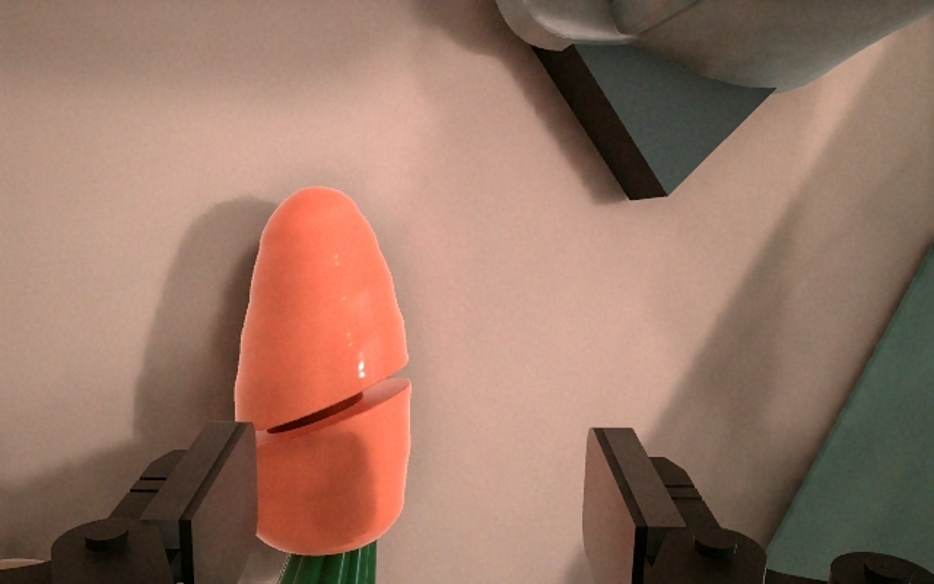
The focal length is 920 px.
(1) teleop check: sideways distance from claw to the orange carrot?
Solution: Left 19 mm
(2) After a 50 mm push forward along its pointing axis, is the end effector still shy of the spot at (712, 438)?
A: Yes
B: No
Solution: A
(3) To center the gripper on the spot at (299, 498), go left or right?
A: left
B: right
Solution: A
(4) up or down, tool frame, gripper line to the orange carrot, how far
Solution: Up 18 mm
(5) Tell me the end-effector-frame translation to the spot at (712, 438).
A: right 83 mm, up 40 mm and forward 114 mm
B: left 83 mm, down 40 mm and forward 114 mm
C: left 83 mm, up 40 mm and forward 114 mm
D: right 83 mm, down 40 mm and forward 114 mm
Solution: D
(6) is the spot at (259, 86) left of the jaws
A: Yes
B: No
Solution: A
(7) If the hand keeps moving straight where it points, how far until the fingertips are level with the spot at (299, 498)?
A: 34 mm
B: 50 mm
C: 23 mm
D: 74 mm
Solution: C
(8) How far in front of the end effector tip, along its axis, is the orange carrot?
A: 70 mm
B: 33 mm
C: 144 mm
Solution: B
